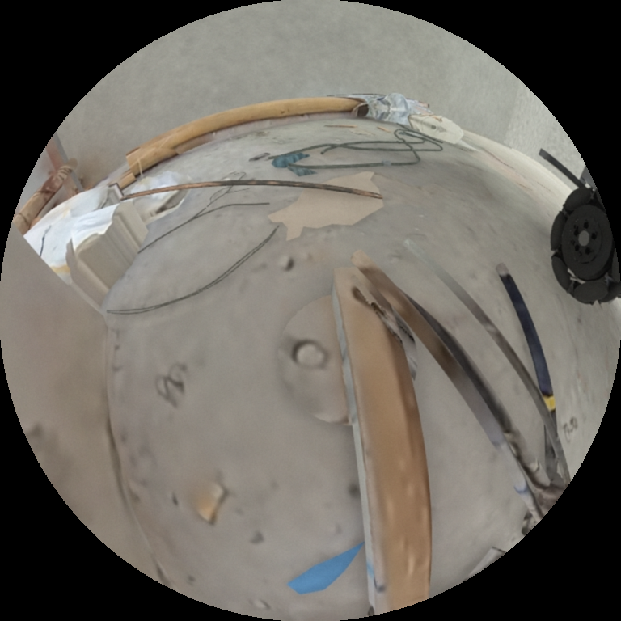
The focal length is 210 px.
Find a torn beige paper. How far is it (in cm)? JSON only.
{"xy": [348, 206], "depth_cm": 19.1}
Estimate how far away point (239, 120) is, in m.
0.40
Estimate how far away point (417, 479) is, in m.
0.06
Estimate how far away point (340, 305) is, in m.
0.10
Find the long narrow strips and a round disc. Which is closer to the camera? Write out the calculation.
Long narrow strips: pixel (504, 450), depth ≈ 5.0 cm
Round disc: pixel (322, 363), depth ≈ 11.1 cm
Comparison: 5.0 < 11.1
Closer: long narrow strips
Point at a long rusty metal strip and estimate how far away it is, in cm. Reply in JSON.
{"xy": [279, 183], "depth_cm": 18.7}
